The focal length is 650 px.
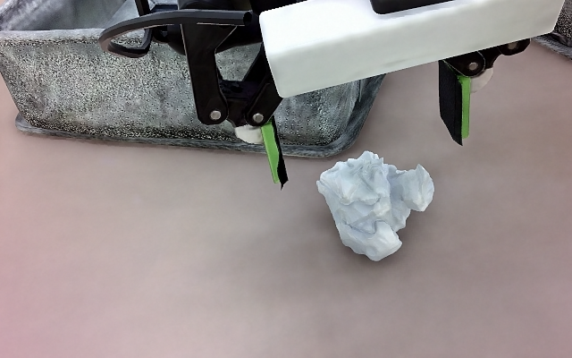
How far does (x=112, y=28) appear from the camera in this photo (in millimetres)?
195

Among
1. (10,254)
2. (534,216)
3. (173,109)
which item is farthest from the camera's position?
(173,109)

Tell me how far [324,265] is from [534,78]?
0.709 ft

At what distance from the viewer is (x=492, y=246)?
0.351m

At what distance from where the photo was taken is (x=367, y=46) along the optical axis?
165mm

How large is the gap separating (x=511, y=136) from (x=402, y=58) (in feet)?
0.877

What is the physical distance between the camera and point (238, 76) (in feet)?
1.335

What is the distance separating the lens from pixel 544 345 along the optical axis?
0.302 metres

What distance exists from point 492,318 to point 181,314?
0.524 ft

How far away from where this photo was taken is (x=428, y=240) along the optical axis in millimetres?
362

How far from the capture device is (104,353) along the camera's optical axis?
13.34 inches

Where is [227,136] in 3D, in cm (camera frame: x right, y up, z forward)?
(-4.0, 2.9, 44.3)

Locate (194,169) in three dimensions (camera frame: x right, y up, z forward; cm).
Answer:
(-6.2, 0.6, 44.2)

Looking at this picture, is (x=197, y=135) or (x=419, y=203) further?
(x=197, y=135)

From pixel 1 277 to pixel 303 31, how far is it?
306 mm

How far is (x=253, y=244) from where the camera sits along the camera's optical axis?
380mm

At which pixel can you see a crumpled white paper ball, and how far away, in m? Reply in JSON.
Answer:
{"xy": [367, 185], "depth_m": 0.345}

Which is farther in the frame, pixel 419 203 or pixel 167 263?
pixel 167 263
